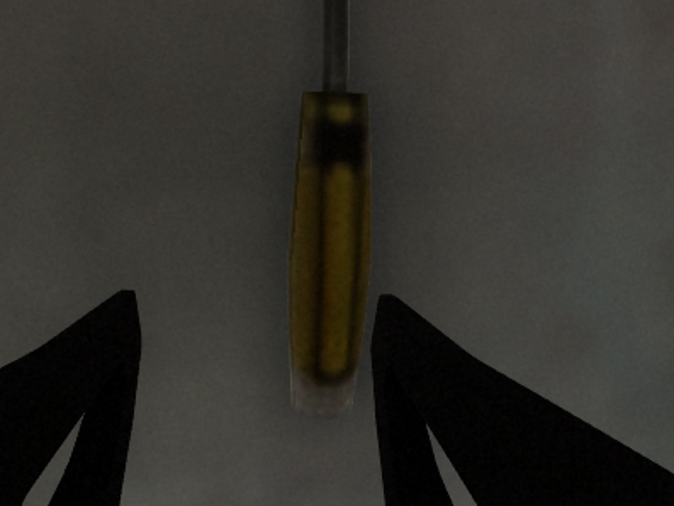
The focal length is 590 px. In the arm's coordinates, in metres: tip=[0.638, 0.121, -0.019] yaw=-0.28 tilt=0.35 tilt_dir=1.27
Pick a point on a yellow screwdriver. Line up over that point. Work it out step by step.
Yellow screwdriver: at (331, 197)
Where the gripper would land: (257, 260)
Offset right in the image ≈ 0.017 m
Offset up in the image ≈ 0.020 m
Image right, in the arm's axes = (cos(yaw), sin(yaw)) = (cos(-0.28), sin(-0.28)) = (0.961, -0.276)
Image up, in the arm's axes = (-sin(yaw), cos(yaw)) = (0.276, 0.961)
Move = offset right * image right + offset up * image up = 0.017 * (0.961, -0.276) + 0.020 * (0.276, 0.961) = (0.022, 0.015) m
Goal = tip + move = (0.638, 0.121) + (0.022, 0.015) = (0.660, 0.136) m
Length of the move = sqrt(0.022^2 + 0.015^2) = 0.027 m
Lined up already (within 0.02 m)? 0.027 >= 0.02, so no
